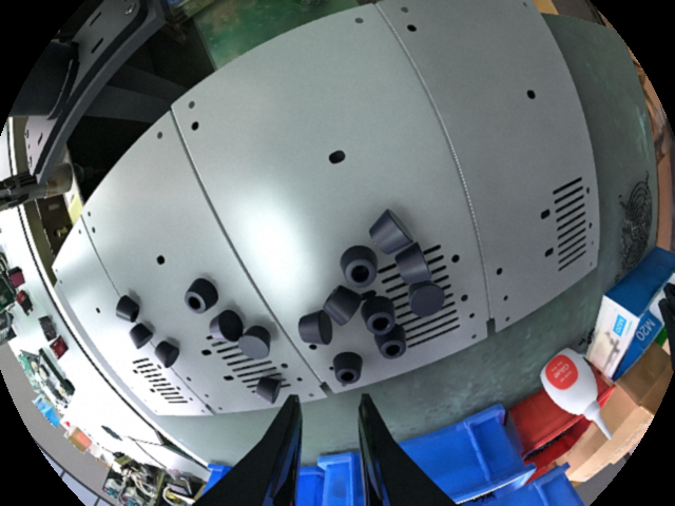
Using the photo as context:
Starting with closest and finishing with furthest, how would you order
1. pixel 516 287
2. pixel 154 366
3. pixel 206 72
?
pixel 516 287 < pixel 154 366 < pixel 206 72

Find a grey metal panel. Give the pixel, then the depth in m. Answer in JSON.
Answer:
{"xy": [160, 207], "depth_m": 0.110}

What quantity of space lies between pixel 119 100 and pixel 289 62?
209 millimetres

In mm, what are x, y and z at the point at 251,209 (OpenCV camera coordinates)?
(-41, -21, 110)

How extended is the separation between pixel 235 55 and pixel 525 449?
1.24 metres

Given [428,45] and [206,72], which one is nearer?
[428,45]

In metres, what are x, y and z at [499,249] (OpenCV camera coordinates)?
(0.088, -0.002, 0.114)

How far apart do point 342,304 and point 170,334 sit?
12.9cm

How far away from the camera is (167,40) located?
617mm

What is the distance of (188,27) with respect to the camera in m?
0.61

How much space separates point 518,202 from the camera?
10.5 cm

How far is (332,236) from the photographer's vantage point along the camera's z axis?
0.374 feet

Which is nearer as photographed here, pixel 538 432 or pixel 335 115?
pixel 335 115

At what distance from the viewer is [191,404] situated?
0.17 m

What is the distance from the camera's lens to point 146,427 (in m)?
0.22

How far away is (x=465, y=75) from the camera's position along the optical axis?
8.5cm

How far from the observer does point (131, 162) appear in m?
0.10

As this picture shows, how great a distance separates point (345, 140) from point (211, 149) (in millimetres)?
64
